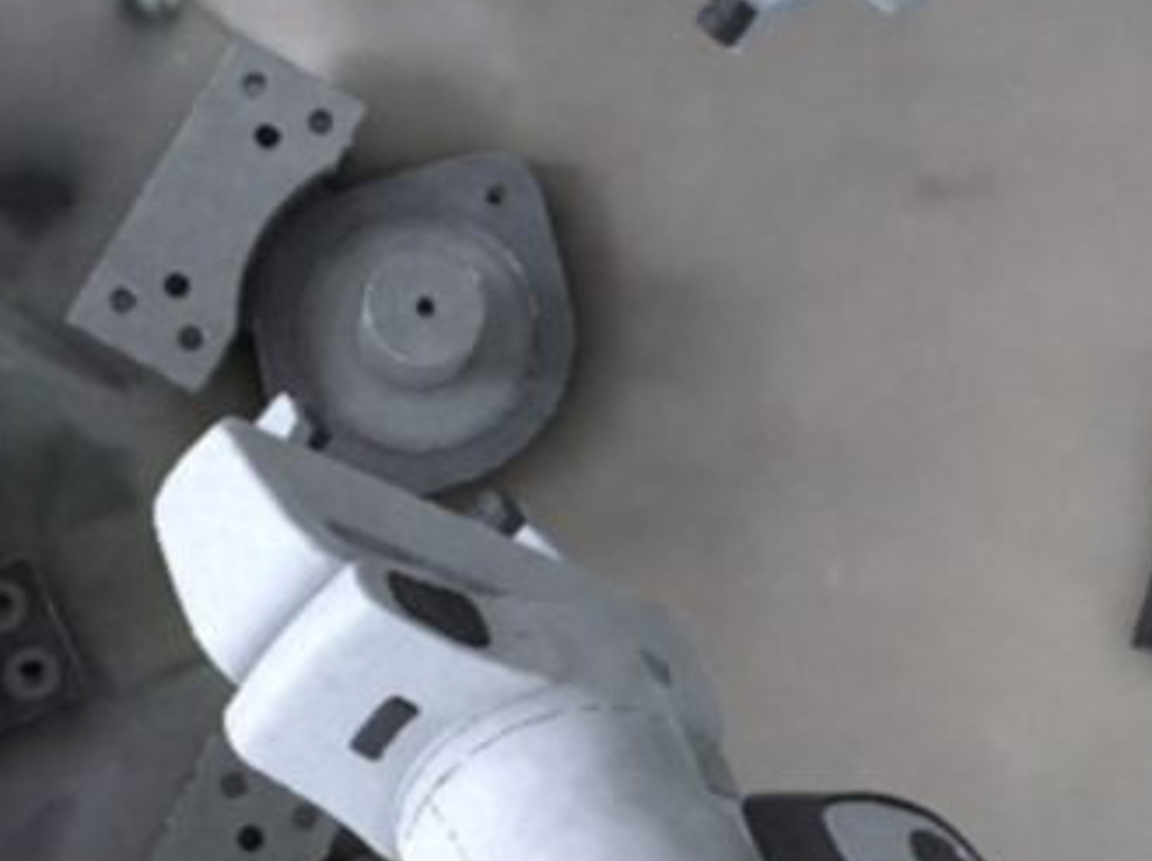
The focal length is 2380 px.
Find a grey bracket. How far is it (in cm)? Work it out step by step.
Pixel: (400, 274)
Edge pixels: (147, 182), (567, 376)
Span in the image = √((567 - 147)² + (376 - 182)²) = 463 px
Physical span ≈ 19.8 cm
Depth = focal length · physical span / span in the image = 2380 · 19.8 / 463 = 101.8 cm
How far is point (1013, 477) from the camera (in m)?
1.109
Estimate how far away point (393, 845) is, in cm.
67.4
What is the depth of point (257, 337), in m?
1.029
